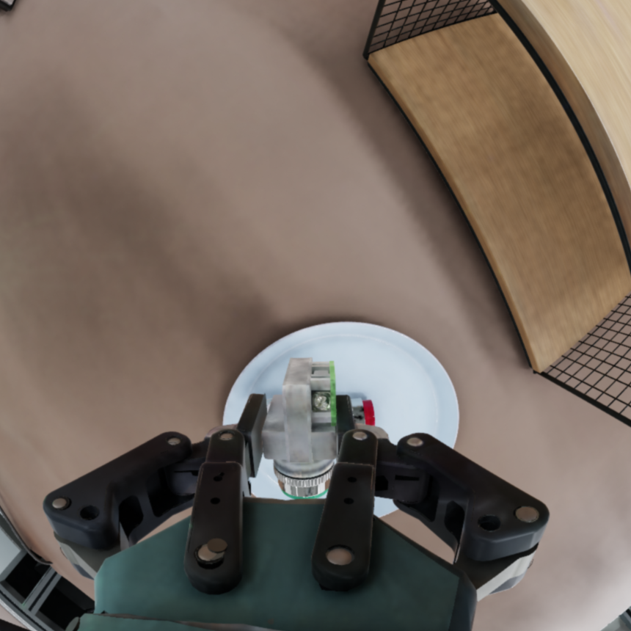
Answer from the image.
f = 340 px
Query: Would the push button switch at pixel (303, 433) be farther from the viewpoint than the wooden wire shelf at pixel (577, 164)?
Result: No
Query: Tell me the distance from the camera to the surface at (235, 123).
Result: Looks like 8.9in.
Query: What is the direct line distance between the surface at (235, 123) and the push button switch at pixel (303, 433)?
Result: Approximately 8.7in.
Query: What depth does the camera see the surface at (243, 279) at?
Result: I'd say 9.8in.
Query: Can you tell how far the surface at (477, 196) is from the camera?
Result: The surface at (477, 196) sits about 8.6in away.
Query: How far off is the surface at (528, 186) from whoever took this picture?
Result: Maybe 8.5in.
